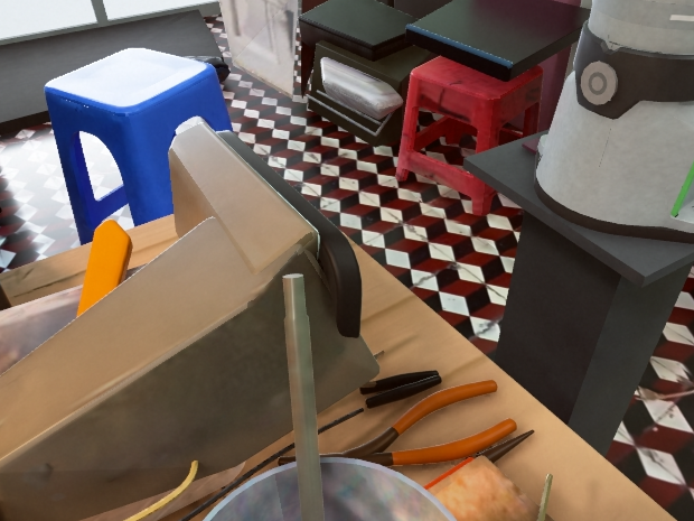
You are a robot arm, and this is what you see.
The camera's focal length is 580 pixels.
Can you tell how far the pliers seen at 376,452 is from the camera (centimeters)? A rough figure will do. About 34 centimeters.
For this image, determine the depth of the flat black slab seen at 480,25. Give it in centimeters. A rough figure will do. About 144 centimeters.
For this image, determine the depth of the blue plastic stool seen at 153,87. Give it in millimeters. About 1179 millimeters.
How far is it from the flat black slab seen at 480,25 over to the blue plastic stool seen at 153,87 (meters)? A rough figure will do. About 0.81 meters.
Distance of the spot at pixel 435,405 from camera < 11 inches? No.
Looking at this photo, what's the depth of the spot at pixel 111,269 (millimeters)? About 346 millimeters.
